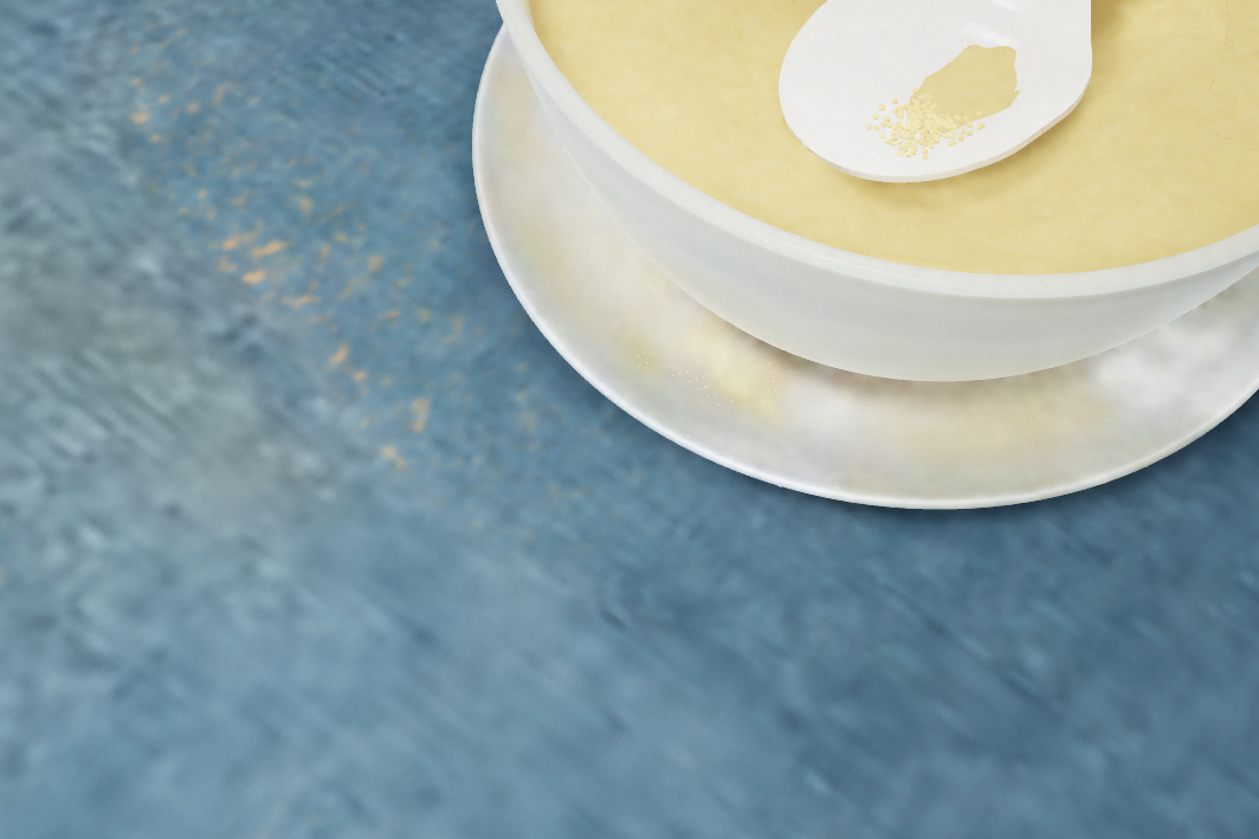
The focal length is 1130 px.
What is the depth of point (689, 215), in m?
0.118
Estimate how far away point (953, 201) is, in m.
0.138
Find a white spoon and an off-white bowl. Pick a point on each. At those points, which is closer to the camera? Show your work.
White spoon: pixel (867, 64), depth ~ 14.9 cm
Off-white bowl: pixel (1108, 311), depth ~ 12.0 cm
Comparison: 12.0 < 14.9
Closer: off-white bowl
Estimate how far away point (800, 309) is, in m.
0.126
